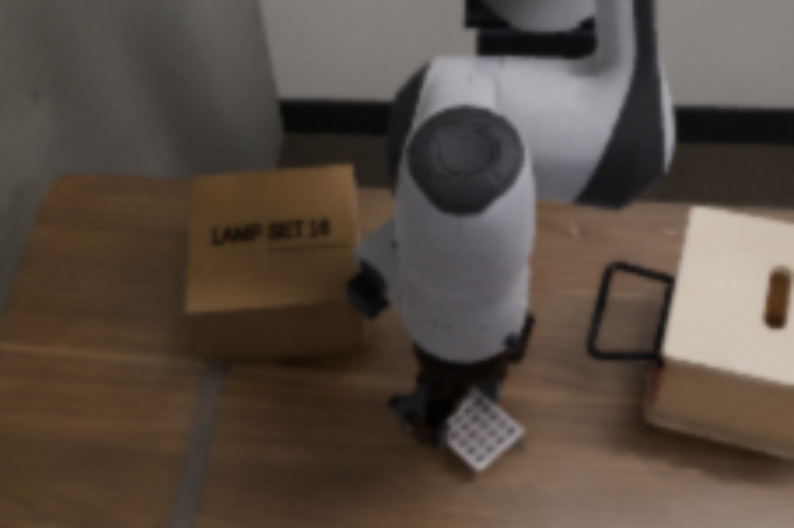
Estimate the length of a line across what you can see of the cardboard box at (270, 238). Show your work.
Actual size ~ 17.0 cm
Endpoints: (266, 172), (278, 356)
Size in pixels = sqrt((278 - 266)**2 + (356 - 172)**2) = 184 px
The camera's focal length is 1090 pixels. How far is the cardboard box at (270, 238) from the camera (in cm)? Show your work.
Depth = focal length * actual size / size in pixels = 1090 * 17.0 / 184 = 100.7 cm
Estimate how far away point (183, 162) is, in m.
1.633
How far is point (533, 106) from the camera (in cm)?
69.9
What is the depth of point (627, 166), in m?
0.690
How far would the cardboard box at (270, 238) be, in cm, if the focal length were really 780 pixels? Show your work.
Depth = focal length * actual size / size in pixels = 780 * 17.0 / 184 = 72.1 cm
